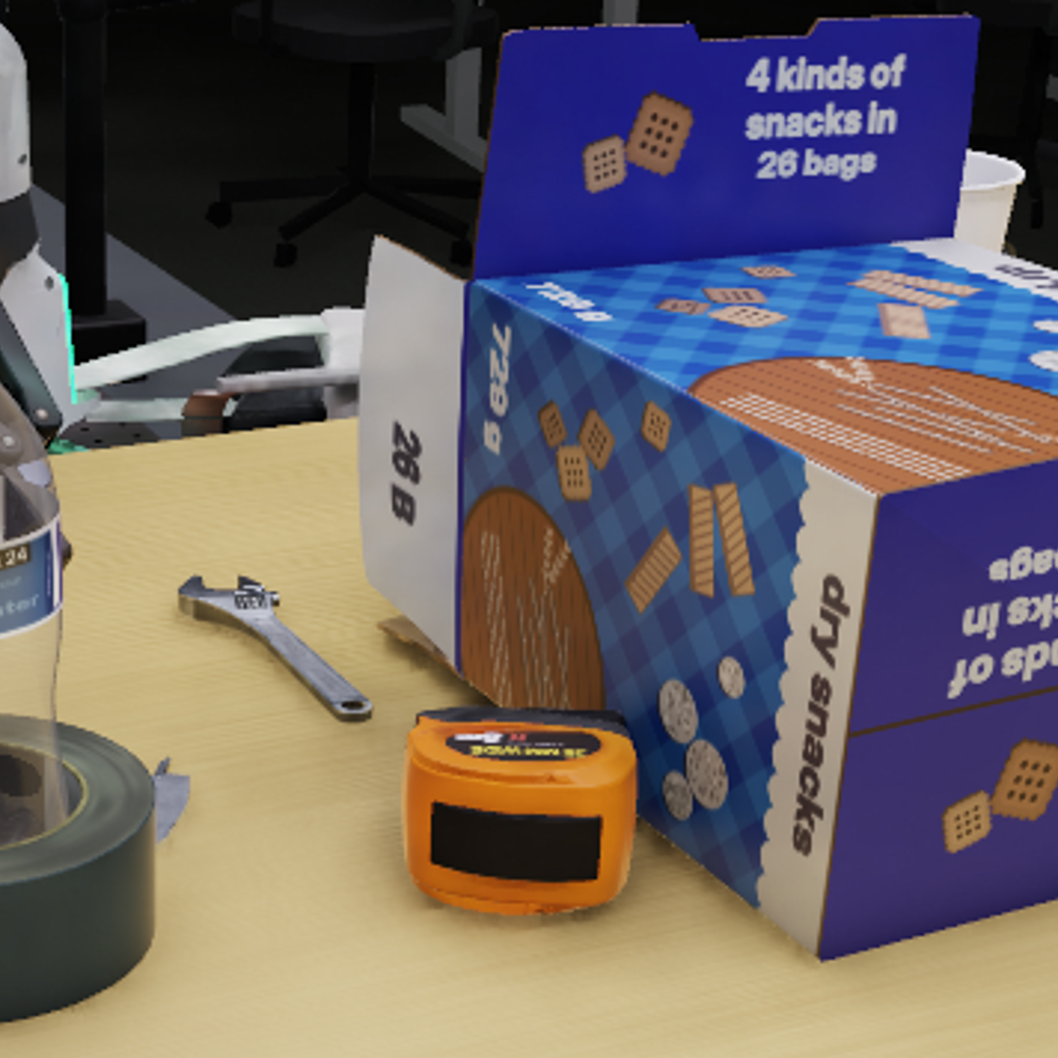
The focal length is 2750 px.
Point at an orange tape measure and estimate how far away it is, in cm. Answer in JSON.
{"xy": [557, 803], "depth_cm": 90.0}
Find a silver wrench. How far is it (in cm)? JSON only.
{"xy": [337, 690], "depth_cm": 107.6}
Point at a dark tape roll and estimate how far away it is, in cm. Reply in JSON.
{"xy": [52, 925], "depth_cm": 84.4}
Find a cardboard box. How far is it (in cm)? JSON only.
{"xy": [887, 717], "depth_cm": 86.4}
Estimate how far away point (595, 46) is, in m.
1.00
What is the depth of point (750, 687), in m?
0.90
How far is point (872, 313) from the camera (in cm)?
99.9
